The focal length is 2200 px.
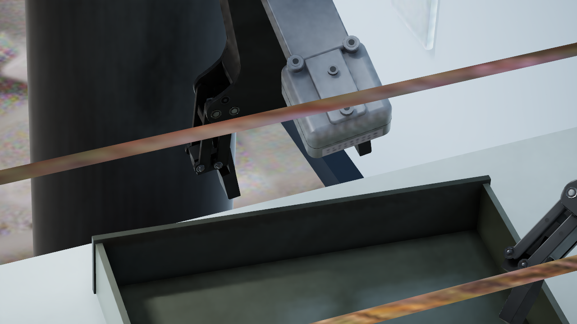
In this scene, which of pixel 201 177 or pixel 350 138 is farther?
pixel 201 177

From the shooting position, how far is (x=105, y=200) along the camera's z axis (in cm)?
133.9

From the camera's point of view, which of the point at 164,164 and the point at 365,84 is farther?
the point at 164,164

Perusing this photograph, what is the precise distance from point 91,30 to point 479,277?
0.861ft

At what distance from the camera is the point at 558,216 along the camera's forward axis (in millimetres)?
1090

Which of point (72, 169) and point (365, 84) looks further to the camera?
point (72, 169)

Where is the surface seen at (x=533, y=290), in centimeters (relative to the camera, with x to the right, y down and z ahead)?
(12.1, 6.4, 109.0)

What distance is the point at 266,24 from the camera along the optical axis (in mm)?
1151

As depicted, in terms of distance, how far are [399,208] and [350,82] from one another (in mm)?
218

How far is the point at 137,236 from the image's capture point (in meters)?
1.205

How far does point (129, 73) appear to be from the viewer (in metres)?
1.278

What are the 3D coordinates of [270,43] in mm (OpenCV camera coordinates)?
(-9, -62, 1161)

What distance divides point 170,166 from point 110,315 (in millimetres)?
163

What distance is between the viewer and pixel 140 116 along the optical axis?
1.298 m

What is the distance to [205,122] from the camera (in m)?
1.188

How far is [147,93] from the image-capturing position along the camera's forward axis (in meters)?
1.288

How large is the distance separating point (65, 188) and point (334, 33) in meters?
0.342

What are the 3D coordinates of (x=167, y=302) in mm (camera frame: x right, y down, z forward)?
(-66, 77, 1215)

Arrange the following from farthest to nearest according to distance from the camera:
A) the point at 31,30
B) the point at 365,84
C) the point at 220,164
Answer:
the point at 31,30
the point at 220,164
the point at 365,84

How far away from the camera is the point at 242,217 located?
1.219 m

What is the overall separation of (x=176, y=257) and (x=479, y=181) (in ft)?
0.587

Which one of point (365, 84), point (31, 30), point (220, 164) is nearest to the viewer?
point (365, 84)

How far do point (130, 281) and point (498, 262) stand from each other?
0.209 meters
